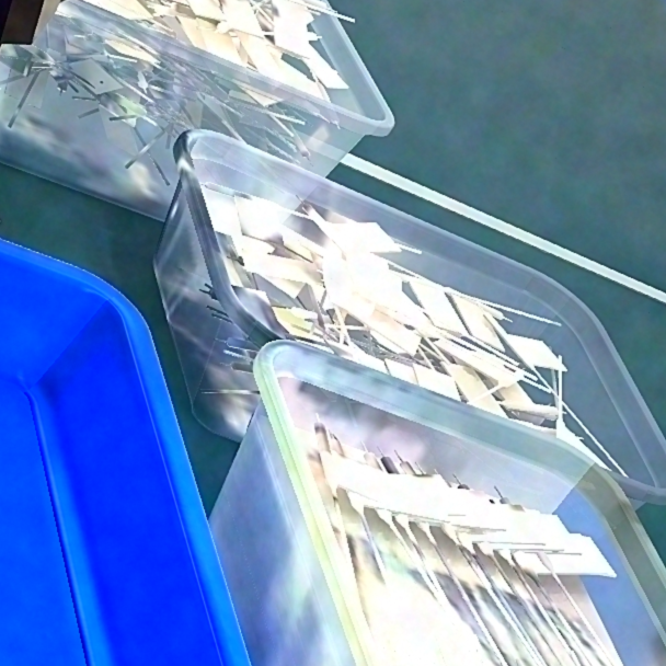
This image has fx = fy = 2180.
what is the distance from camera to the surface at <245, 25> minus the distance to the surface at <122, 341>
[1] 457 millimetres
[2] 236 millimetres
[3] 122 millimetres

3

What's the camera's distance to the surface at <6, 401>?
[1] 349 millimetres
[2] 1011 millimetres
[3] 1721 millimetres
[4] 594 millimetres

4

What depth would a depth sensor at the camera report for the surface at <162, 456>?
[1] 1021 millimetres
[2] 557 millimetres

2

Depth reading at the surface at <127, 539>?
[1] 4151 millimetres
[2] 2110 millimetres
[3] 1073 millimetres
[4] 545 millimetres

4

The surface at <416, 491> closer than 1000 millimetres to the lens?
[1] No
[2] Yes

2

